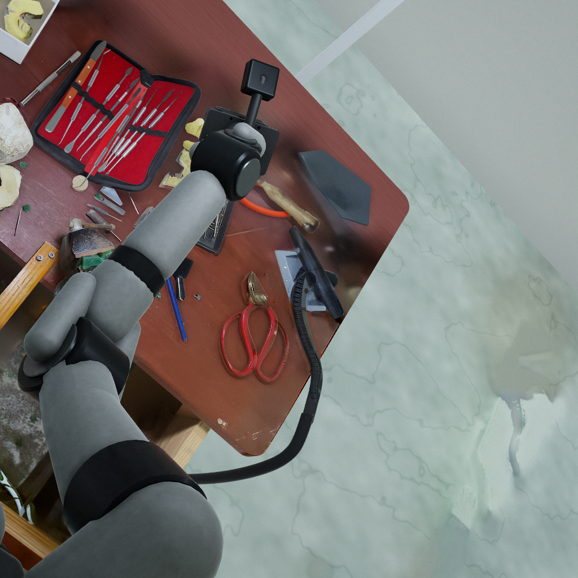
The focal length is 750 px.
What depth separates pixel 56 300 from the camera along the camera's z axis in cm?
71.2

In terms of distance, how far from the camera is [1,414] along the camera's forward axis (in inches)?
40.94

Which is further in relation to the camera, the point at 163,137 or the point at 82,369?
the point at 163,137

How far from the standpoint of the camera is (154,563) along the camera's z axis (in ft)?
1.505

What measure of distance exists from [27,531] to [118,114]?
0.565 metres

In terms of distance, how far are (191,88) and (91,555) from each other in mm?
777

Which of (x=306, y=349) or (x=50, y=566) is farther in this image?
(x=306, y=349)

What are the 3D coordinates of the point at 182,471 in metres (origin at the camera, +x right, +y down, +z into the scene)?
(-0.075, 0.129, 0.529)

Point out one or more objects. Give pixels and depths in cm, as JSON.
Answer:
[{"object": "dark grey slab", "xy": [338, 180], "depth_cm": 125.4}, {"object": "tool pouch", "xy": [143, 172], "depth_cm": 101.0}, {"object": "hose", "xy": [298, 295], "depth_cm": 113.0}, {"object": "wooden bench pin", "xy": [18, 292], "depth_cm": 91.7}, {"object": "black tool handle", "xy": [303, 247], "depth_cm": 115.3}]

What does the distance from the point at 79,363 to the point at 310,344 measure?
50.7 cm

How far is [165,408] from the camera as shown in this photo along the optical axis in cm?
117.7

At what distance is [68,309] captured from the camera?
2.315ft

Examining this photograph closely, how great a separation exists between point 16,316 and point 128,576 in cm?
71.0

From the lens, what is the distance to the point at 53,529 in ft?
3.321

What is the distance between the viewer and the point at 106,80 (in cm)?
106.5

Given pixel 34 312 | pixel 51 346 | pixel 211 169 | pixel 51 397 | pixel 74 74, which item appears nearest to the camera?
pixel 51 397

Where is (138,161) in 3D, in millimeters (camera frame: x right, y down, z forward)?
(-206, -174, 1022)

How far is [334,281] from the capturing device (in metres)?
1.177
